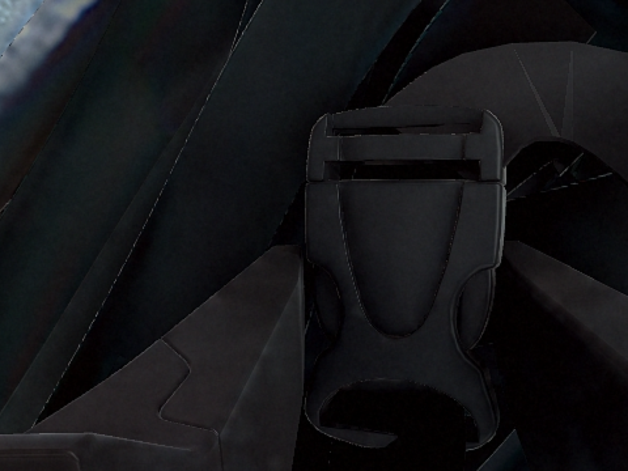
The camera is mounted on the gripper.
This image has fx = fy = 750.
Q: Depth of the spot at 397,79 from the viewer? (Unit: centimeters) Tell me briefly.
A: The spot at 397,79 sits 11.0 centimeters from the camera.
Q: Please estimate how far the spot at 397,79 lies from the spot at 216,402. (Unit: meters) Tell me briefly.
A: The Euclidean distance from the spot at 397,79 to the spot at 216,402 measures 0.064 meters.
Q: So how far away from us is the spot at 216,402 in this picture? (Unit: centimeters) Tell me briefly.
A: The camera is separated from the spot at 216,402 by 6.2 centimeters.
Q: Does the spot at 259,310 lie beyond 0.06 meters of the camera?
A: yes
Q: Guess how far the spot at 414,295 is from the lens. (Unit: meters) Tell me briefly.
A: Looking through the camera, the spot at 414,295 is about 0.094 meters away.
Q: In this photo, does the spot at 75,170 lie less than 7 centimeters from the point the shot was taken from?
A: no
